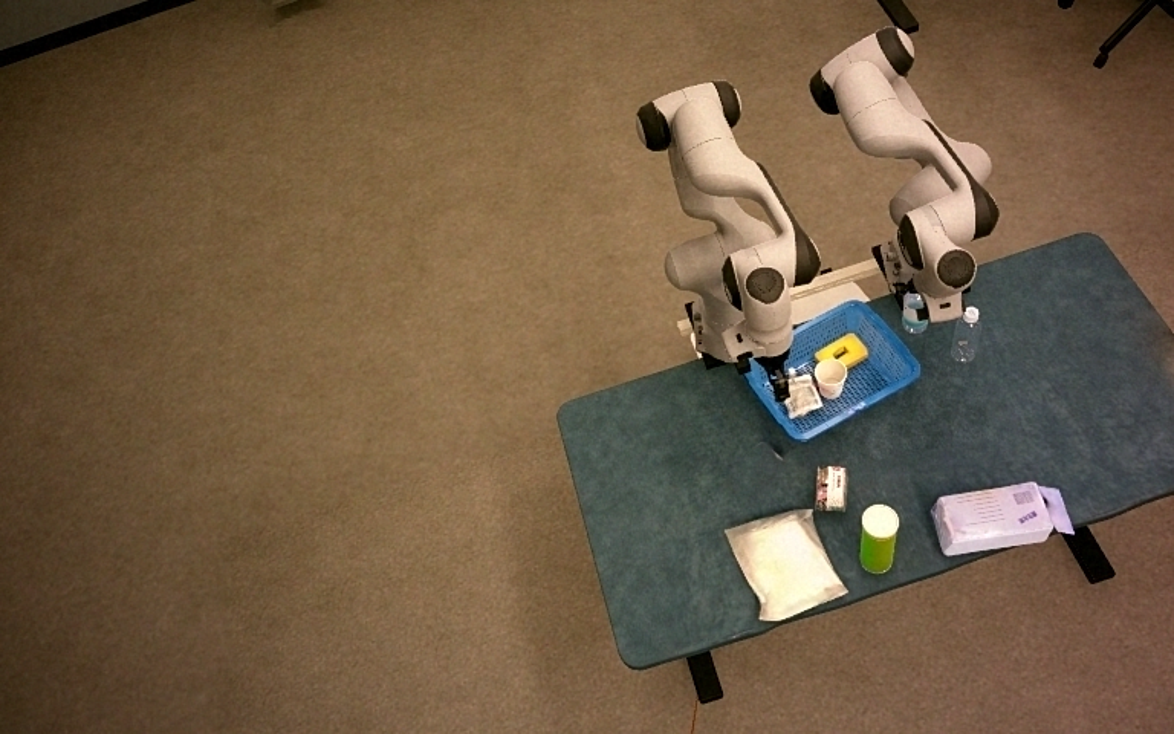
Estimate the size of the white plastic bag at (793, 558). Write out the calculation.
True size ≈ 17.6 cm
Opposite edges: (746, 578), (822, 547)
Size in pixels = √((822 - 746)² + (578 - 547)²) = 82 px
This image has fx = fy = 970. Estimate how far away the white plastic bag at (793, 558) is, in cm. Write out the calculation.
Depth = focal length × true size / size in pixels = 970 × 17.6 / 82 = 208.2 cm
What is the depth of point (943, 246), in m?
1.777
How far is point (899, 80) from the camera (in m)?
2.032
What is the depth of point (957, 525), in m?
1.985
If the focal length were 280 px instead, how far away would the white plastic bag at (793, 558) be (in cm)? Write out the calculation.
Depth = focal length × true size / size in pixels = 280 × 17.6 / 82 = 60.1 cm
